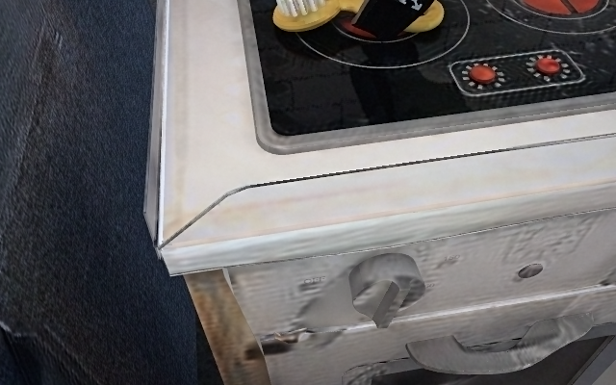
Pixel column 451, row 348 lies at roughly 36cm from the camera.
Pixel column 82, row 259 has a depth from the camera of 52cm.
Between the gray stove knob @ column 381, row 291 and pixel column 213, row 360, the one that comes first in depth is the gray stove knob @ column 381, row 291.
Pixel column 372, row 265 is at a depth of 28cm.
Comparing how far pixel column 81, row 133 and pixel column 66, row 252 are from the camera, the farther is pixel column 81, row 133.
Measured from the camera, pixel column 114, row 50 is 76cm away.
